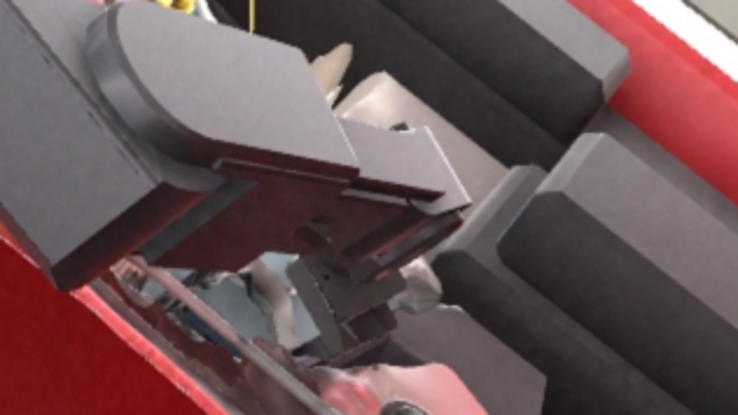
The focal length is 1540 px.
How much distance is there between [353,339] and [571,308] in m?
0.57

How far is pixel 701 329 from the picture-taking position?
151.1cm

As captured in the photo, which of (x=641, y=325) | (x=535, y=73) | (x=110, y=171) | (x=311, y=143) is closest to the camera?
(x=110, y=171)

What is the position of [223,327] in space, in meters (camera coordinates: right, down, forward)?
(-0.095, 0.079, 1.009)

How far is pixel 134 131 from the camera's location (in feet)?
2.17

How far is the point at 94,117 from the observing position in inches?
25.52

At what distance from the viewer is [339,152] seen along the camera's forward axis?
2.505 feet

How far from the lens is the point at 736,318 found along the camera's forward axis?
1.53 metres

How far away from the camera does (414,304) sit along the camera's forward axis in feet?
4.06

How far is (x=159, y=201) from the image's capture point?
0.67 metres

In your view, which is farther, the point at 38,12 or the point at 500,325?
the point at 500,325

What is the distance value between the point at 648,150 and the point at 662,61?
0.382 feet

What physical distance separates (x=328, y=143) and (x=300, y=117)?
20mm

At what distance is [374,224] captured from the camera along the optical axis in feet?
2.89

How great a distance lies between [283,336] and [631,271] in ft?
1.79

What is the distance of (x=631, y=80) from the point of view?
199.9 cm

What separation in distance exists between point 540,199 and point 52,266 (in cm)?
90.6

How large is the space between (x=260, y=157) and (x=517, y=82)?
3.778 feet

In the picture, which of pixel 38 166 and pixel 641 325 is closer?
pixel 38 166

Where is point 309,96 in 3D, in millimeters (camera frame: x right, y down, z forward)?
(-30, -55, 773)

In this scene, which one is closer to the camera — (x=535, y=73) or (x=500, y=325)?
(x=500, y=325)

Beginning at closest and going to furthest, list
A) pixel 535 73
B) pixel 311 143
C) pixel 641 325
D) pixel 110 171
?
pixel 110 171 < pixel 311 143 < pixel 641 325 < pixel 535 73

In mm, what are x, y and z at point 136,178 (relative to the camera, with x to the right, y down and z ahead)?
(-97, -12, 650)
